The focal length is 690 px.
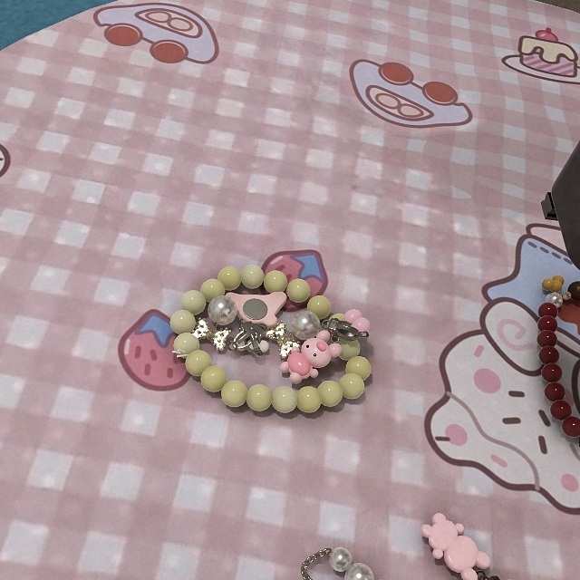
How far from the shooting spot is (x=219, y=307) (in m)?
0.266

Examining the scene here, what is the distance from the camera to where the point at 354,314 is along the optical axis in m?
0.265

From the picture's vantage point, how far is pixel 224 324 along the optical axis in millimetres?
271

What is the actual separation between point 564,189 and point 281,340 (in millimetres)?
117

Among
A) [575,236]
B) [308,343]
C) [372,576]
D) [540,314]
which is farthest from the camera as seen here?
[540,314]

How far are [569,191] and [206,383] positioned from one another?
137 mm

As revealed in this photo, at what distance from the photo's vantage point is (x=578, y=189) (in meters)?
0.197

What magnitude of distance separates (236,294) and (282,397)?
50 millimetres

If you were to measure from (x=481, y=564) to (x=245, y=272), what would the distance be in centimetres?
13.7

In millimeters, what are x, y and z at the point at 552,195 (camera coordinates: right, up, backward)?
(81, 29, -213)

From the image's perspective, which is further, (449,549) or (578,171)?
(449,549)

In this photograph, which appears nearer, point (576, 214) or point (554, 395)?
point (576, 214)

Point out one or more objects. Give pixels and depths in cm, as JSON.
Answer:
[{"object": "pink triangle charm", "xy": [252, 321], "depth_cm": 27.2}, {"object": "dark red bead bracelet", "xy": [547, 340], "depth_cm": 28.4}, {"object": "pale yellow bead bracelet", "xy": [326, 397], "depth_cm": 25.4}, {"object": "shiny pearly bead", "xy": [306, 319], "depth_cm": 26.8}, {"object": "pink pig charm", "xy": [315, 350], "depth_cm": 25.9}]

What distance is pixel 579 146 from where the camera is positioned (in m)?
0.199

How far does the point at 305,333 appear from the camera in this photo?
26.8 centimetres

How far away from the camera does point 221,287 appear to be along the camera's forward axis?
275 mm

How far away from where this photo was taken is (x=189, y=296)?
26.8 centimetres

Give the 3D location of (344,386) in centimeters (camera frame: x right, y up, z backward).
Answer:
(2.0, -3.6, -25.7)
